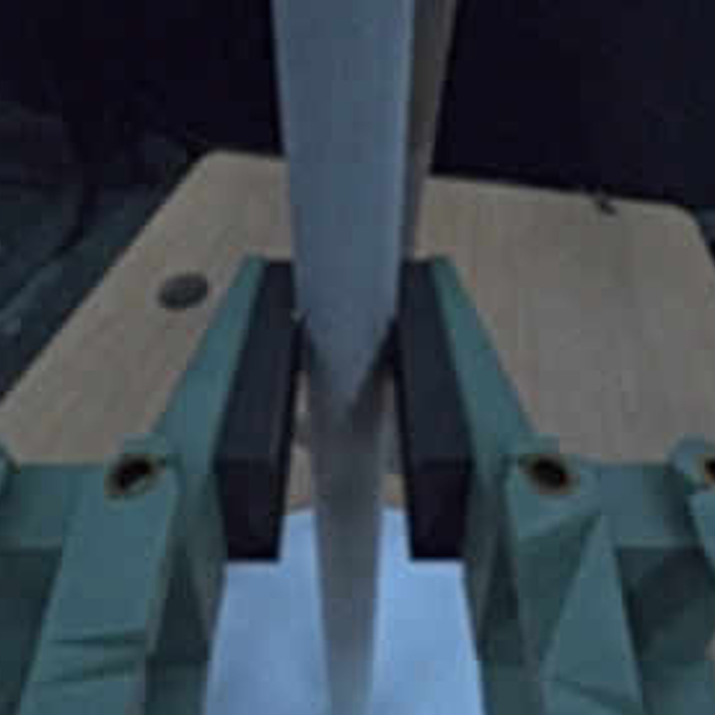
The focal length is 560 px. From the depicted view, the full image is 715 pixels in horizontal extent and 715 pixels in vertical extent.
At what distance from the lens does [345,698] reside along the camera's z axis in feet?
0.81

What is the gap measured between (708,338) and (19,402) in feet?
1.91

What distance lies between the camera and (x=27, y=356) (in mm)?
1268

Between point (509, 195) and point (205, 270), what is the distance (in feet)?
1.18

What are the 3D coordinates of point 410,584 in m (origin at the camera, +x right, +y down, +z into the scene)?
(0.029, 0.111, 0.357)

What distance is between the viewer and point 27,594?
2.87 inches

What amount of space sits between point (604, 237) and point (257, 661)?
49.8cm

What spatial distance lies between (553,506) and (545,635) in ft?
0.04

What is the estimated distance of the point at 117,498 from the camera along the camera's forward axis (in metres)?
0.07

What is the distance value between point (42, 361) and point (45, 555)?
1.582 feet

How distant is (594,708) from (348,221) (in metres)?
0.06

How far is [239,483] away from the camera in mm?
80

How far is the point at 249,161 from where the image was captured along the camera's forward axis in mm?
681

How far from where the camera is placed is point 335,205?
79 mm

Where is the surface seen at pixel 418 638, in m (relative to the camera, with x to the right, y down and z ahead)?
(0.031, 0.130, 0.342)

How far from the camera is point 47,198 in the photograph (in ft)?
5.32

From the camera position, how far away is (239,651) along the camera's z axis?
1.108 feet

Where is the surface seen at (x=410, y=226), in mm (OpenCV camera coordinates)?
(14, -37, 142)
